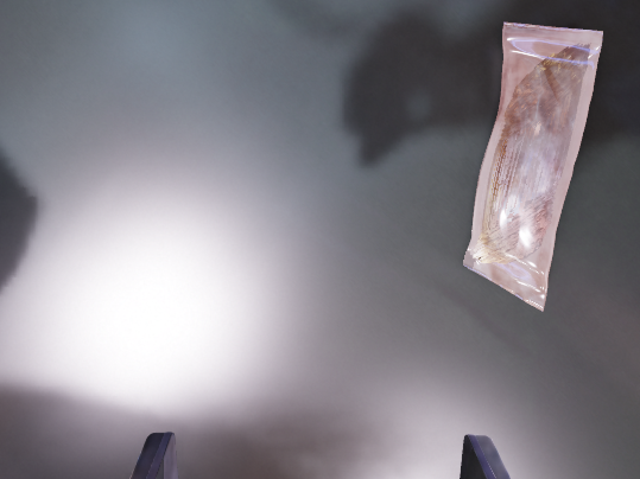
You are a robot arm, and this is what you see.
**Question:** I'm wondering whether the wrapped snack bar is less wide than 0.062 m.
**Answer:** Yep.

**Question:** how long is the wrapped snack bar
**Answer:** 0.125 m.

